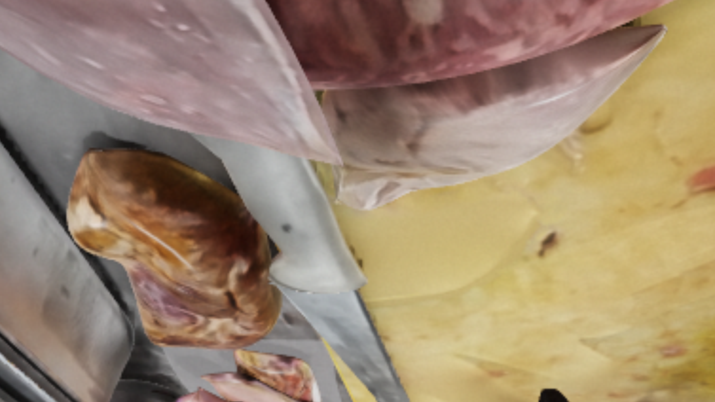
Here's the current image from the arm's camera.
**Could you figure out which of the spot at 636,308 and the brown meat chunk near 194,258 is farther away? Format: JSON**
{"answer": "spot at 636,308"}

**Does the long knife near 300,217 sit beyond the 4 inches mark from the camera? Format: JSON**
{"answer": true}

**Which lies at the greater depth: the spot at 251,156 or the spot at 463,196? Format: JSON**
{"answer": "spot at 463,196"}

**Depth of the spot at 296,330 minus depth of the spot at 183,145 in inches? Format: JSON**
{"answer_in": 5.0}

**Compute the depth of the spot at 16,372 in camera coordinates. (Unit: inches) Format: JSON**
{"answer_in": 9.9}

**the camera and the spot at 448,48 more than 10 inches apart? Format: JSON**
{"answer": false}

